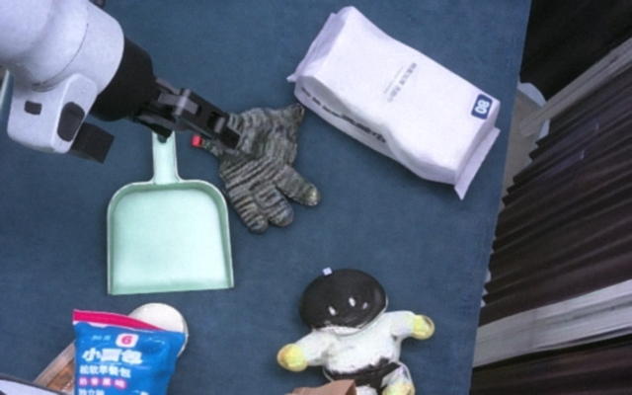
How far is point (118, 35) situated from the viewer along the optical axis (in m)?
1.247

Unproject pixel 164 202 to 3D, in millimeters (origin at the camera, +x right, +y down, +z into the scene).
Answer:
(-173, 6, 1691)

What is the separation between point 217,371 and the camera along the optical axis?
166.9 cm

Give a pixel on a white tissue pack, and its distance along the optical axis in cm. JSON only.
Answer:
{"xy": [437, 136], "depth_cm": 165.2}

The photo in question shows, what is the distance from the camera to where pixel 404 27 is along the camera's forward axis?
1.780 m

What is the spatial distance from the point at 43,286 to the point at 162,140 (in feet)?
0.704

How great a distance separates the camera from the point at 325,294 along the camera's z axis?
1.638 metres

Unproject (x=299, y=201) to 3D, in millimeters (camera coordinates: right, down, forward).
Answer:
(-19, 5, 1709)

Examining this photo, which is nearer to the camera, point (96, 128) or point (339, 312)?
point (96, 128)

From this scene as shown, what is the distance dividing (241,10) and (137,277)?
34.1 centimetres

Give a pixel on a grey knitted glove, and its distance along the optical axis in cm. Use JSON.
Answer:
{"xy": [243, 173], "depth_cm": 170.0}

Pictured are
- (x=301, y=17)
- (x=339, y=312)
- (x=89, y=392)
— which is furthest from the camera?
(x=301, y=17)

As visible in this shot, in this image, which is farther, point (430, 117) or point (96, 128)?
point (430, 117)

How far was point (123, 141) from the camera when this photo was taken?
169.9 centimetres

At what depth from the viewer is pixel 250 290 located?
1.692m

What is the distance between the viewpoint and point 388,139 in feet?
5.490

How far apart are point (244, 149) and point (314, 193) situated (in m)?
0.095

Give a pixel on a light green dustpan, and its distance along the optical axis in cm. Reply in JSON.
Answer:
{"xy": [161, 238], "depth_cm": 168.4}

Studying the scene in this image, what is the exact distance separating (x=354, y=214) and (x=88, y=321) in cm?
34.9

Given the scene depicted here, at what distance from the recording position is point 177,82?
5.650 feet
